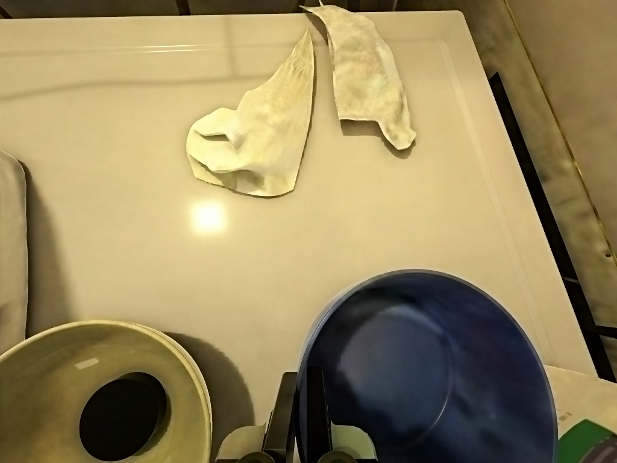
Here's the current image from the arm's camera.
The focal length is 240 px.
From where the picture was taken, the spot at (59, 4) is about 43.2 centimetres away.
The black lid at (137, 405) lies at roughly 16.2 centimetres from the camera.
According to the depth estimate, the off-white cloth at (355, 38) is 23.0 centimetres from the camera.
